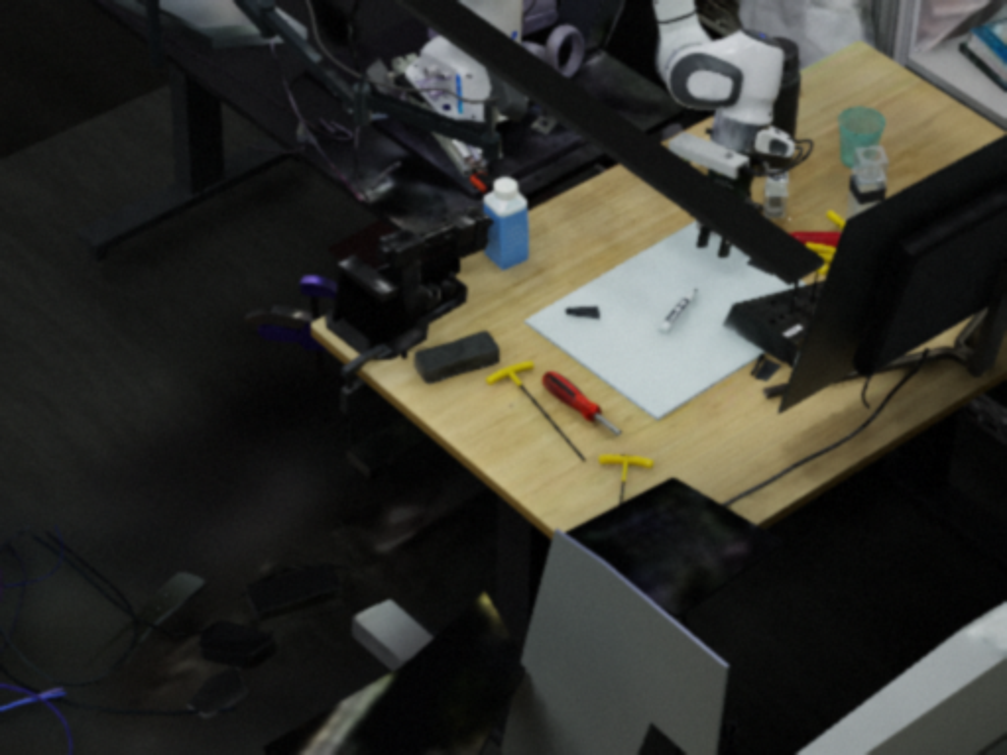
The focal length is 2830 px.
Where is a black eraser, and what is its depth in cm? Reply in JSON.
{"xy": [437, 366], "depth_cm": 429.5}
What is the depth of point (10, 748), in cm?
474.2
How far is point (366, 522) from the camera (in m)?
5.15
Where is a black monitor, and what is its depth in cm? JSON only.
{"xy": [958, 244], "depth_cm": 401.4}
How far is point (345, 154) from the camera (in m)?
4.75
